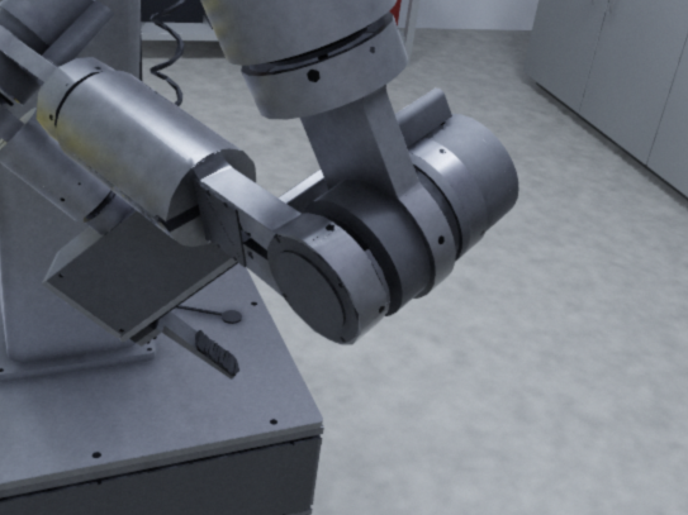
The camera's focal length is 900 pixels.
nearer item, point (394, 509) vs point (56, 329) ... point (56, 329)
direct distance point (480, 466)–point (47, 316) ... 0.869 meters
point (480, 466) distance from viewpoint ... 1.659 meters
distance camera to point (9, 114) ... 0.668 meters
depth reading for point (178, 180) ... 0.543 meters
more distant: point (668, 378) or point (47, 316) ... point (668, 378)
